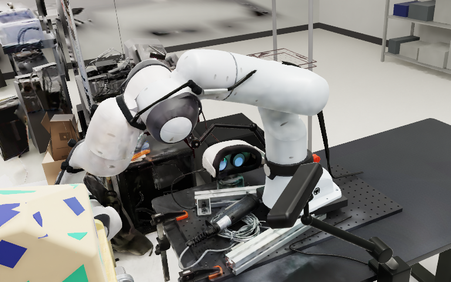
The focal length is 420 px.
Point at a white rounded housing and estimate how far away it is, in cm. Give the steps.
Position in the image: (225, 165)
Endpoints: (202, 164), (261, 150)
Apparent span = √((261 − 202)² + (164 − 150)²) = 61 px
True span ≈ 19.8 cm
Depth = focal length × true span / apparent span = 420 × 19.8 / 61 = 136.3 cm
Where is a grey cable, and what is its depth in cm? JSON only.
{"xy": [252, 218], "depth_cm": 116.2}
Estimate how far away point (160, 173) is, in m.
2.278
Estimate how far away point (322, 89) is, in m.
0.949
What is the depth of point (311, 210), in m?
1.124
